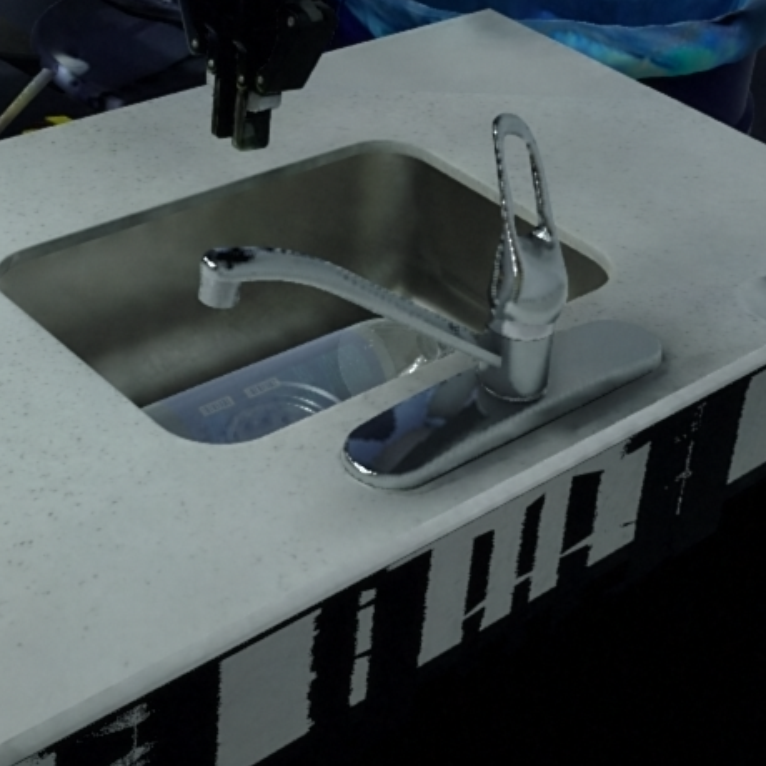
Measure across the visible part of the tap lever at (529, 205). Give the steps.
Physical size ≈ 12.0 cm
Edges: (526, 322), (531, 133)
Apparent size = √((531 - 526)² + (322 - 133)²) = 189 px
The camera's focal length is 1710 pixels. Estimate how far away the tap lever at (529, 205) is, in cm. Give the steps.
Distance = focal length × physical size / apparent size = 1710 × 12.0 / 189 = 108.6 cm
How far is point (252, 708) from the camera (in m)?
0.77
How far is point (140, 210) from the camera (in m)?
1.24
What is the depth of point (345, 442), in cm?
100.5
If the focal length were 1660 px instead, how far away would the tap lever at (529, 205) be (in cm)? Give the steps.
Distance = focal length × physical size / apparent size = 1660 × 12.0 / 189 = 105.4 cm
